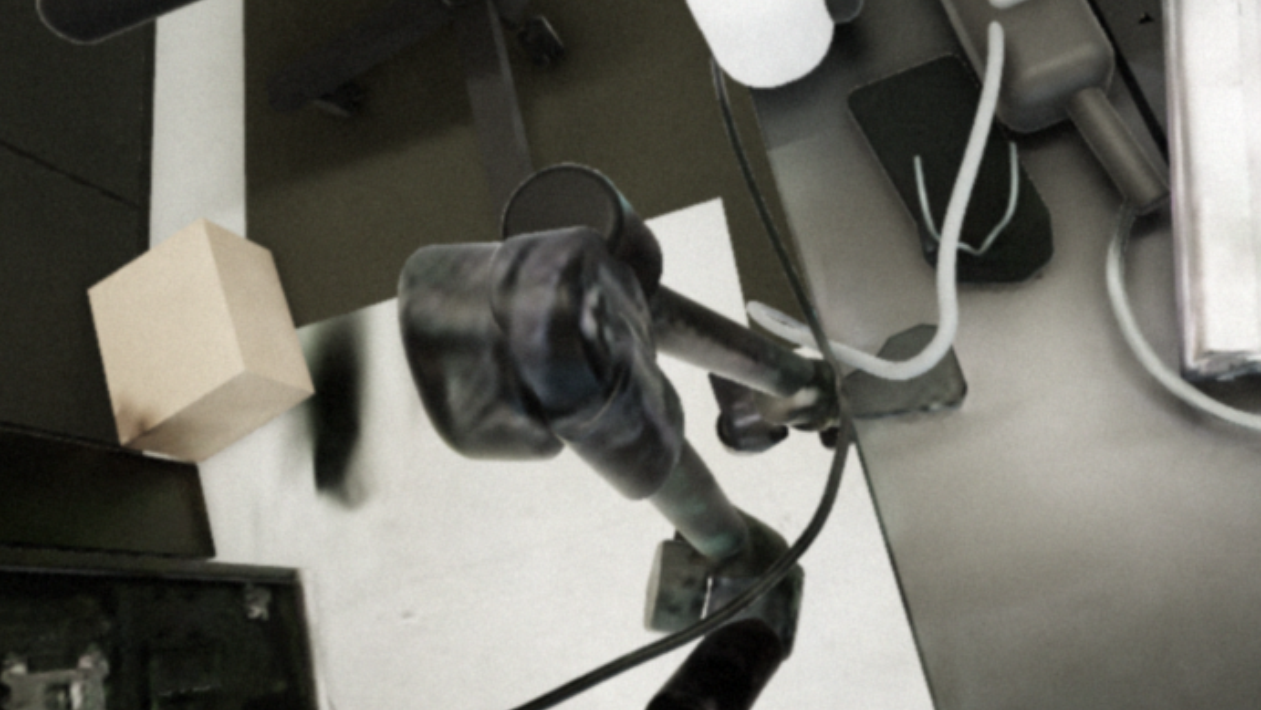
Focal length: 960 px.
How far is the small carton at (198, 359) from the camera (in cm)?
126.5
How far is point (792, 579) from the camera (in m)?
0.292
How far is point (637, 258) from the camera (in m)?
0.189
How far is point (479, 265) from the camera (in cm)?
16.6
